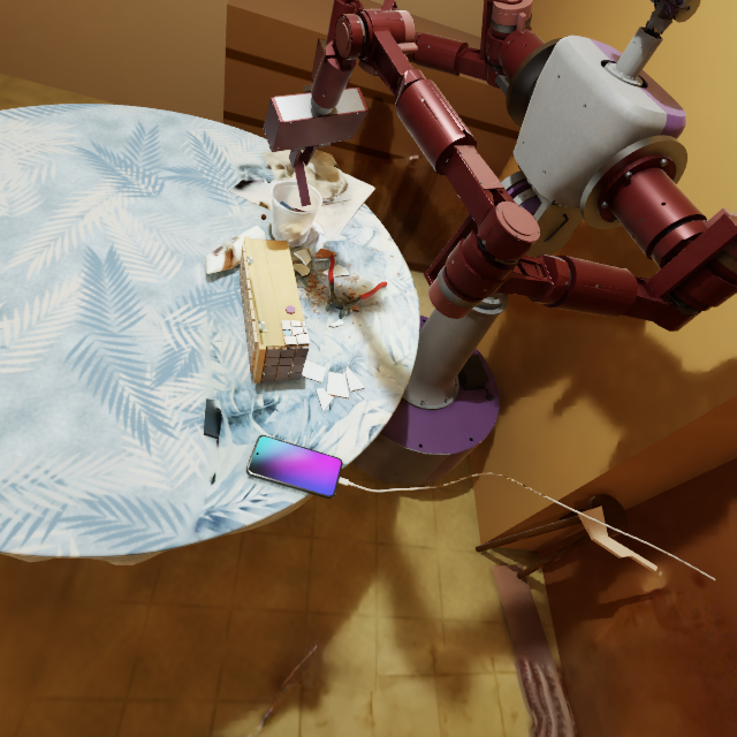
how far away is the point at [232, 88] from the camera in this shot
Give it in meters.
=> 1.636 m
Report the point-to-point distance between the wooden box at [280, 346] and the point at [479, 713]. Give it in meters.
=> 1.219 m
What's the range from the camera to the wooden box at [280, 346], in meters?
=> 0.818 m
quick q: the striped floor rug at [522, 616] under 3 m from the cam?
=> yep
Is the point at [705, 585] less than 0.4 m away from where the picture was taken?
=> nope
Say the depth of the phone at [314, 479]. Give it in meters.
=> 0.795 m
